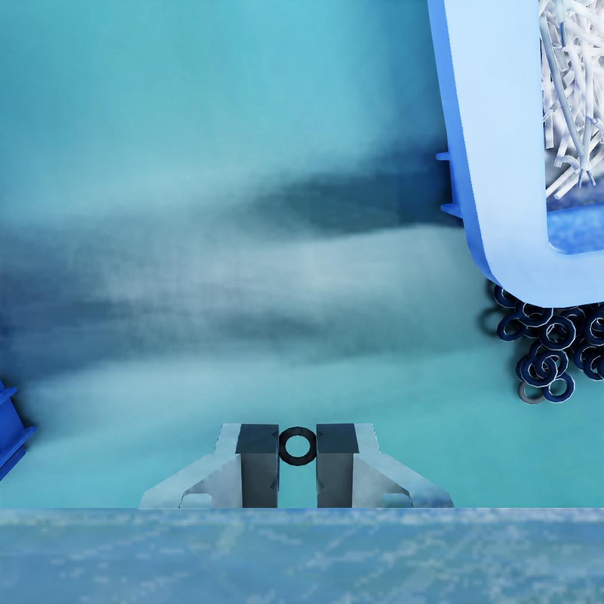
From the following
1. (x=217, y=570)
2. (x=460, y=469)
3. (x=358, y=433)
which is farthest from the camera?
(x=460, y=469)

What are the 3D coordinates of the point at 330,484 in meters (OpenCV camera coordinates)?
(0.007, 0.043, 0.125)

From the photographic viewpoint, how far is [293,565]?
0.08m

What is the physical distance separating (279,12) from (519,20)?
8.5 centimetres

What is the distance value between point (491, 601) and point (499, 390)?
12.9cm

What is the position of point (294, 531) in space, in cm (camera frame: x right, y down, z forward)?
(-0.1, 3.6, 8.3)

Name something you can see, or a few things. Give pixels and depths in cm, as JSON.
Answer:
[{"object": "black ring", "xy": [286, 435], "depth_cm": 13.8}]

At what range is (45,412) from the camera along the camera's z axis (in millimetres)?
192

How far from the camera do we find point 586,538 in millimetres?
82

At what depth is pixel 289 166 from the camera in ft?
0.56

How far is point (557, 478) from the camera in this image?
0.20m

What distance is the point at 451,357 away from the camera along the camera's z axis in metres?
0.19

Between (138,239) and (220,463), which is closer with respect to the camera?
(220,463)

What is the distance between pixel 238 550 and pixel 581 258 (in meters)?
0.09

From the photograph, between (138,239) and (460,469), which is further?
(460,469)

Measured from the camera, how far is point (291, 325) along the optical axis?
18.4 centimetres

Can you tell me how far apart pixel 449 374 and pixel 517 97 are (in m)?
0.11

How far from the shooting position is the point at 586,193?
148 millimetres
